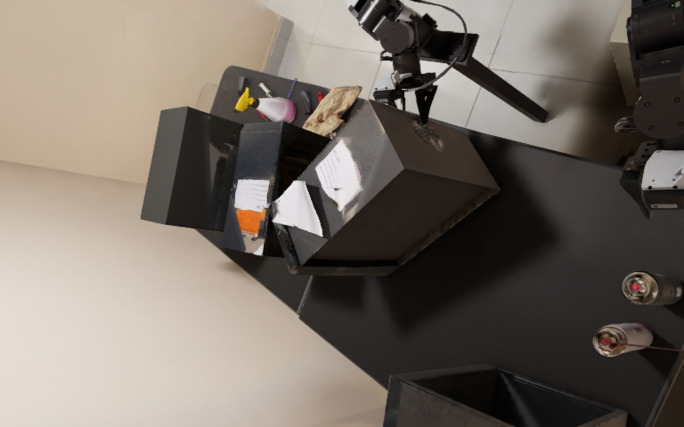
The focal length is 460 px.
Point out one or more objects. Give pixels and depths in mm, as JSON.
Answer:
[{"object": "grey pc case", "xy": [403, 184], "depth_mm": 904}, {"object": "white paper", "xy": [295, 200], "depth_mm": 1020}, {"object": "squeeze bottle", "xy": [286, 114], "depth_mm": 1576}]

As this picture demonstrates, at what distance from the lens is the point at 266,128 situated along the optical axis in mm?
1142

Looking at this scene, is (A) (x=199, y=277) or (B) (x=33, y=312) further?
(A) (x=199, y=277)

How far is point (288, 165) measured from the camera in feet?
4.376

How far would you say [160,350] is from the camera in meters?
1.112

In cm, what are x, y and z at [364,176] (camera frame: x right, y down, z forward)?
(4.3, -7.1, 88.3)

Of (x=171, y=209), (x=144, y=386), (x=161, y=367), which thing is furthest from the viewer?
(x=171, y=209)

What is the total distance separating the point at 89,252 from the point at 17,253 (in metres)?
0.212

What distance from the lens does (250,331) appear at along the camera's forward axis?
1.361 metres

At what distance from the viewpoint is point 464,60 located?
118.5 centimetres

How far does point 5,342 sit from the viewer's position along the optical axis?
37.75 inches

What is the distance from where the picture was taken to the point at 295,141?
1.136 metres

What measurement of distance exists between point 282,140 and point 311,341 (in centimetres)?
65.9

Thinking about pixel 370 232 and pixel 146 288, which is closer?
pixel 370 232

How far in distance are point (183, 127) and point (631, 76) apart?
4.250ft

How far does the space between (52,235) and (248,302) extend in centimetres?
70.4

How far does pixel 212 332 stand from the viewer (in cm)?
128.2

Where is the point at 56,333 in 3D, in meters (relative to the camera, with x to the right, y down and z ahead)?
(-0.646, 0.271, 1.045)
